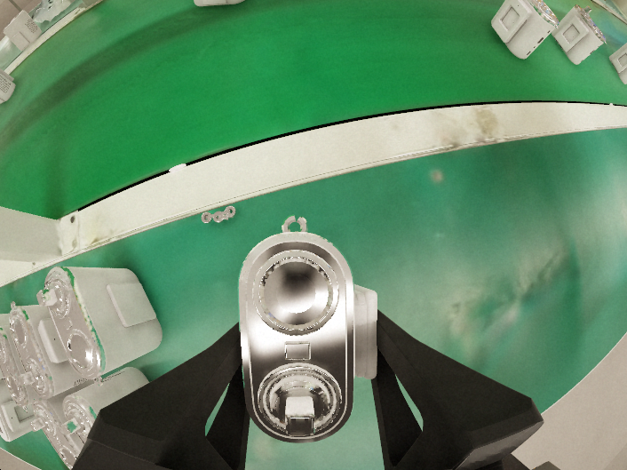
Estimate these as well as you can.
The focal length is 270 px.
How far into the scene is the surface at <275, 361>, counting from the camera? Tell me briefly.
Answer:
Around 7.9 cm.
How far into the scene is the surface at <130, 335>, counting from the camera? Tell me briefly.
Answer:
Around 14.8 cm.
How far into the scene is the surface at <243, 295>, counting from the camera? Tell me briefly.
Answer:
Around 8.0 cm.
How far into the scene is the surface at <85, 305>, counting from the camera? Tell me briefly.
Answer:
Around 12.1 cm.
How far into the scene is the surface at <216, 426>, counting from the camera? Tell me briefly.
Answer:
Around 7.8 cm.
